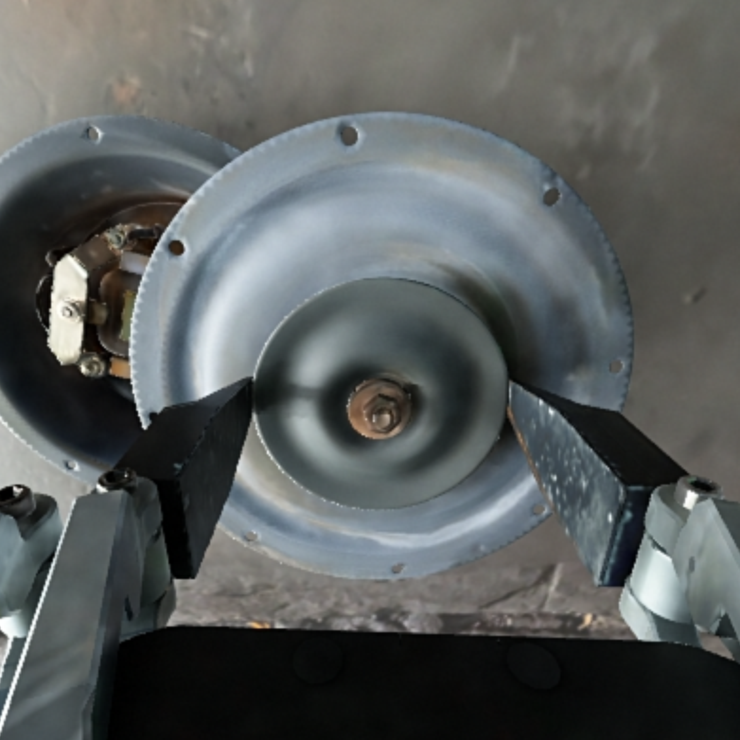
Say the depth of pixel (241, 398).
Approximately 11.4 cm.
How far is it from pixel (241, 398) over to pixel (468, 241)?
Straight line: 6.8 cm.
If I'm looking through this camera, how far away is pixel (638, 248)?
Roughly 19.8 cm.
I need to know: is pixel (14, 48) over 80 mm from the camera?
Yes.
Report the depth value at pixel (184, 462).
It's about 7.7 cm away.
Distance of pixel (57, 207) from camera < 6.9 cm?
No.
